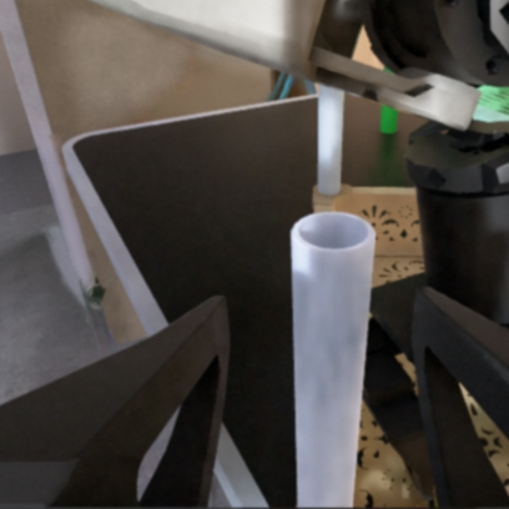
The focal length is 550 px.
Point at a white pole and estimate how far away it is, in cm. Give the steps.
Pixel: (338, 353)
Edge pixels: (294, 359), (365, 359)
Size in pixels = 365 - 294 = 71 px
Actual size ≈ 1.8 cm
Depth = focal length × actual size / size in pixels = 550 × 1.8 / 71 = 13.9 cm
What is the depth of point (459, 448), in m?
0.10
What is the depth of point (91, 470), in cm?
5.7
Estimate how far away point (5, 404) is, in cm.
6.6
